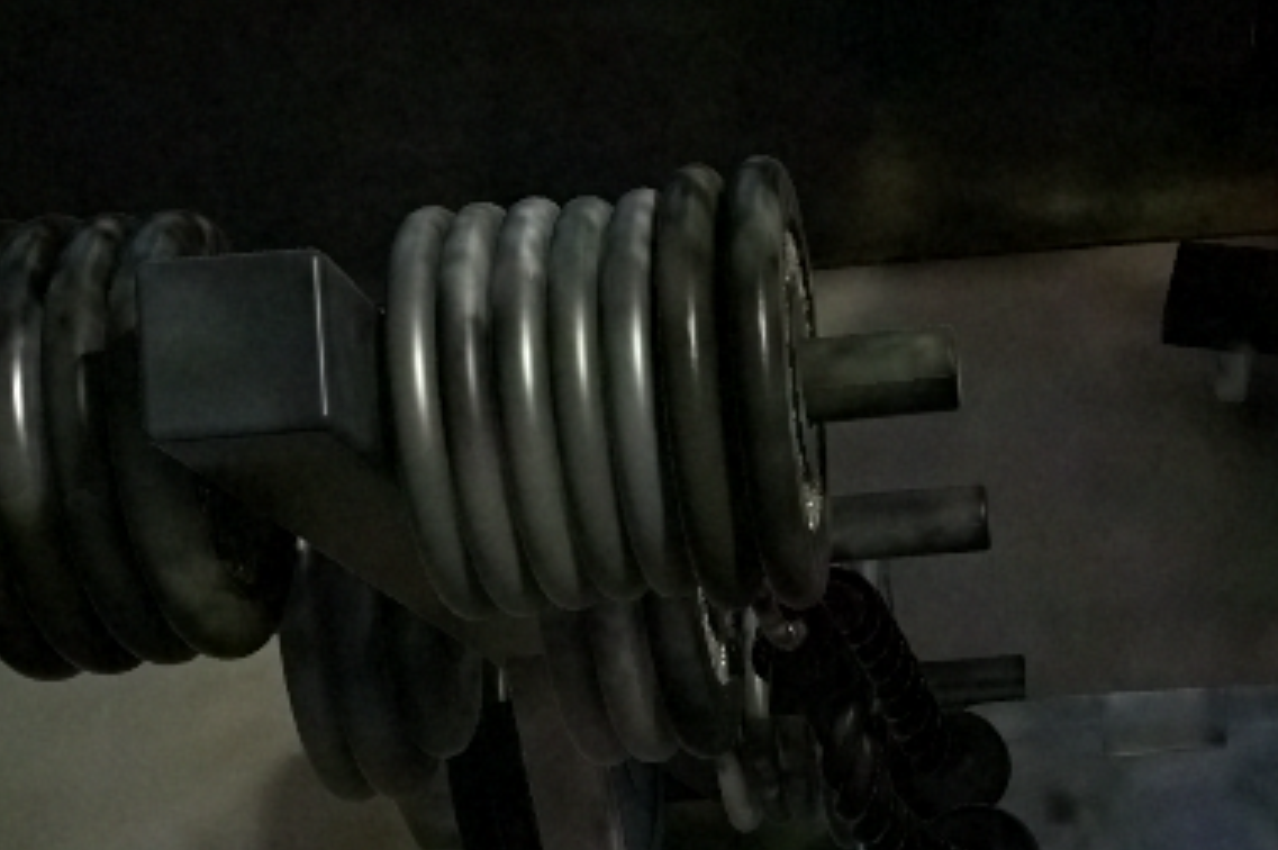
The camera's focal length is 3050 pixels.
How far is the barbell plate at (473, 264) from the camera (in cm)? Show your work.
Actual size ≈ 11.6 cm
Edge pixels: (460, 209), (508, 613)
Apparent size = √((508 - 460)² + (613 - 209)²) = 407 px
Depth = focal length · actual size / apparent size = 3050 · 11.6 / 407 = 86.9 cm
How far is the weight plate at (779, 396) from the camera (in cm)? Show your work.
Actual size ≈ 13.0 cm
Edge pixels: (757, 155), (799, 609)
Apparent size = √((799 - 757)² + (609 - 155)²) = 456 px
Depth = focal length · actual size / apparent size = 3050 · 13.0 / 456 = 87.0 cm
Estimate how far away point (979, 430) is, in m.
2.12
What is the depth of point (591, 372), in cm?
84.6
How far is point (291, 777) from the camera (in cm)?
202.5
